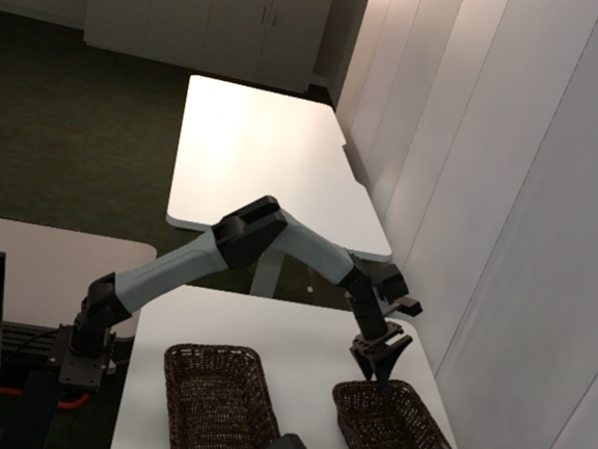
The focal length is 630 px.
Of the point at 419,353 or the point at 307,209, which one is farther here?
the point at 307,209

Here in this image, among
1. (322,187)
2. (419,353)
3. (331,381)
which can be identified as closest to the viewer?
(331,381)

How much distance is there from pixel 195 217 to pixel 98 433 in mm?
793

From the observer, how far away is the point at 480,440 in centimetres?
124.1

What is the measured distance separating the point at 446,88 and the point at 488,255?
2.141 ft

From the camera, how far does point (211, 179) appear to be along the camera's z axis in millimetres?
2101

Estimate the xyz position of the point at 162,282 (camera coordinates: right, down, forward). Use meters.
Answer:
(-0.242, 0.102, 1.126)

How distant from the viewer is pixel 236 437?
1.180 m

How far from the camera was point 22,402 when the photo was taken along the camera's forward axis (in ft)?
3.485

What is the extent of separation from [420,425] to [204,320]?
537 millimetres

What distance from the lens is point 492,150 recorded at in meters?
1.424

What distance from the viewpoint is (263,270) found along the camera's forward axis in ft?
6.668

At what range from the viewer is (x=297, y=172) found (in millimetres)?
2338

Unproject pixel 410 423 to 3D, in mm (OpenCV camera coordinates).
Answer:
(230, 409, 1304)

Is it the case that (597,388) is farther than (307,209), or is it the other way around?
(307,209)

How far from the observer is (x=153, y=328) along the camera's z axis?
1402 mm

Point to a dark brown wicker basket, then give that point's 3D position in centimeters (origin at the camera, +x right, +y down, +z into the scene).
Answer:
(172, 368), at (-24.8, 28.2, 124.8)

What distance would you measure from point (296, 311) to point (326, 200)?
0.674m
